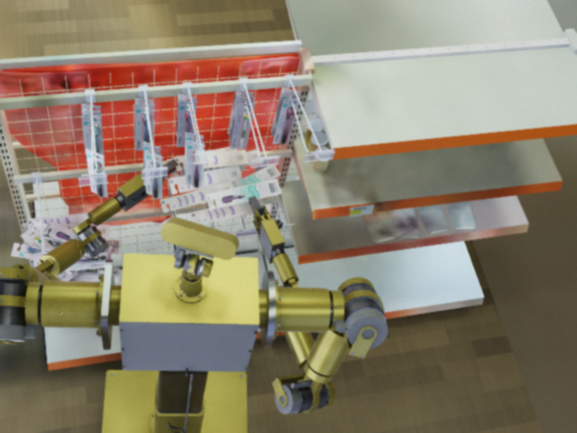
1. For this photo, is the flat bag at (397, 221) or point (99, 216) closer to the camera?
Point (99, 216).
2. Which is at a greater distance from the camera, point (233, 349) or the slim pack at (211, 176)?
The slim pack at (211, 176) lies farther out.
3. Tell me how far into the scene point (146, 400) sits, measured from the camera.
Approximately 287 cm.
4. i need the depth for point (426, 136)
It's roughly 234 cm from the lens.
5. Point (381, 384) — depth?
Point (381, 384) sits about 332 cm away.
6. Give me the depth of point (483, 70).
About 252 cm.
7. need distance point (99, 216) to the slim pack at (211, 176)
About 39 cm.
